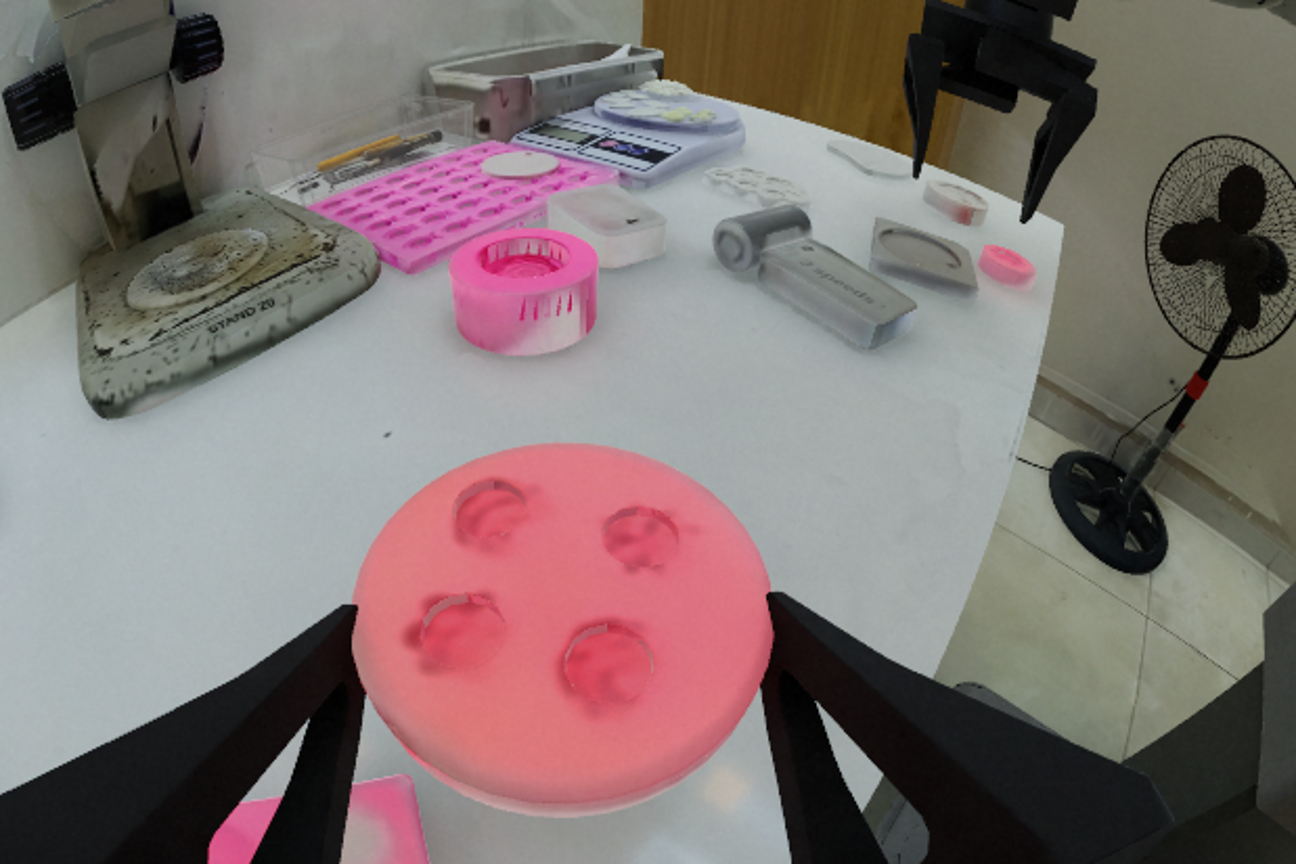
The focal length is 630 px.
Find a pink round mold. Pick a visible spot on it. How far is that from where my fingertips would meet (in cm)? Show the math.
Where the fingertips would meet: at (560, 628), depth ≈ 11.2 cm
Pink round mold: at (539, 298), depth ≈ 28.2 cm
Ahead = object depth − fingertip depth = 28.2 − 11.2 = 17.0 cm
Right of the fingertips ≈ -1.5 cm
Down from the fingertips ≈ -10.3 cm
Total distance = √(ahead² + right² + down²) = √(17.0² + (-1.5)² + (-10.3)²) = 19.9 cm
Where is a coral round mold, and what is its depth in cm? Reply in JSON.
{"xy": [643, 582], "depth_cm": 11.2}
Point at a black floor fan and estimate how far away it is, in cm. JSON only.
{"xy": [1116, 498], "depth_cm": 116.9}
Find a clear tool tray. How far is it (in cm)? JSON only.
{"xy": [440, 130], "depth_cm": 49.3}
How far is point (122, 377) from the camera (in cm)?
26.4
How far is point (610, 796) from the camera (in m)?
0.084
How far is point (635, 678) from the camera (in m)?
0.102
